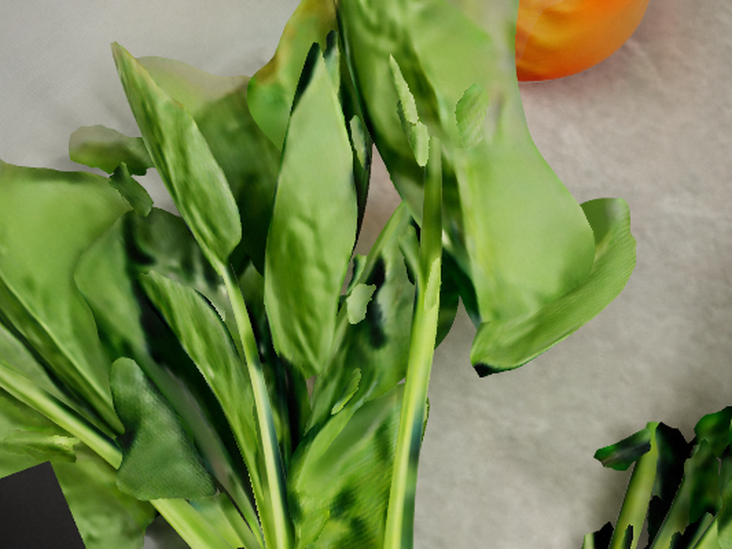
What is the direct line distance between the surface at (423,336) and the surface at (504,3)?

9.6 cm

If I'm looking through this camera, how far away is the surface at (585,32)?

98.1 cm

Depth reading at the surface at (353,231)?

87.5 cm

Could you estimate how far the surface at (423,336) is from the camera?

86.9 cm

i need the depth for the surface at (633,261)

88.0 cm

